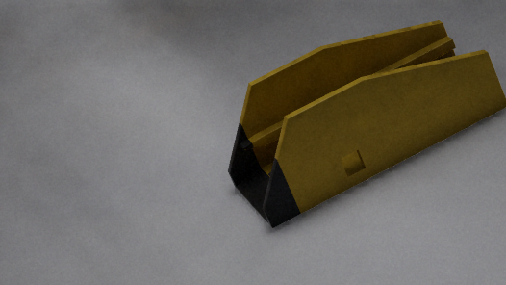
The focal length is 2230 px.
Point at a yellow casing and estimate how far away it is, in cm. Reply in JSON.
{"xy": [315, 130], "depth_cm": 51.3}
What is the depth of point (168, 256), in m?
0.53
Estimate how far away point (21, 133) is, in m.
0.64
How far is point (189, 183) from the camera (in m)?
0.56
